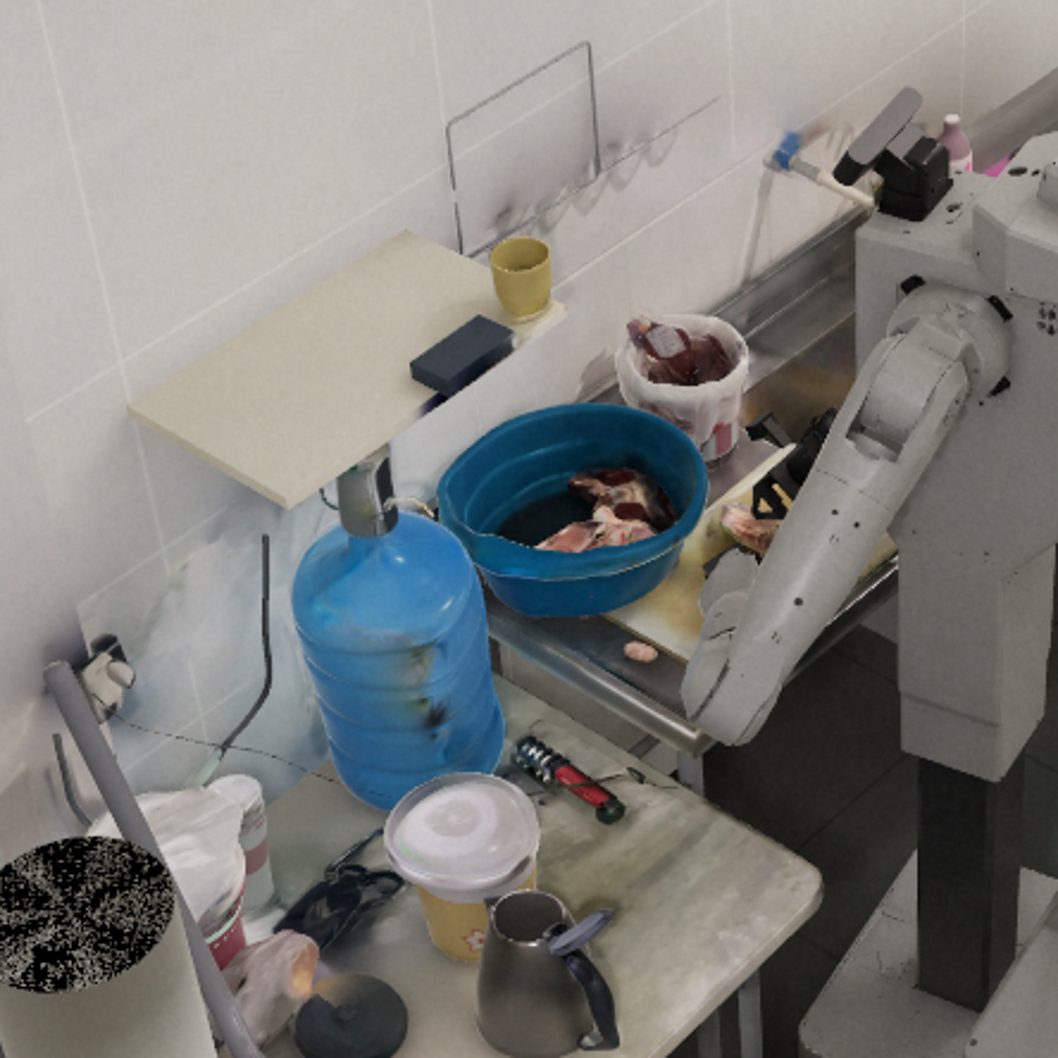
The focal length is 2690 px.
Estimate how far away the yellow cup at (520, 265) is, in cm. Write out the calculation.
True size ~ 10.8 cm
Edge pixels: (517, 238), (528, 314)
Size in the image = sqrt((528 - 517)**2 + (314 - 238)**2) = 77 px
Depth = focal length * true size / size in the image = 2690 * 10.8 / 77 = 377.3 cm
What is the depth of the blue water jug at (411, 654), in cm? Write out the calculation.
True size ~ 26.0 cm
Edge pixels: (312, 682), (488, 633)
Size in the image = sqrt((488 - 312)**2 + (682 - 633)**2) = 183 px
Depth = focal length * true size / size in the image = 2690 * 26.0 / 183 = 382.2 cm
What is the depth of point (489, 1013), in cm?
351.0
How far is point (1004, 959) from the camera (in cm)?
416.1
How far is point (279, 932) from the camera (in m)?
3.658
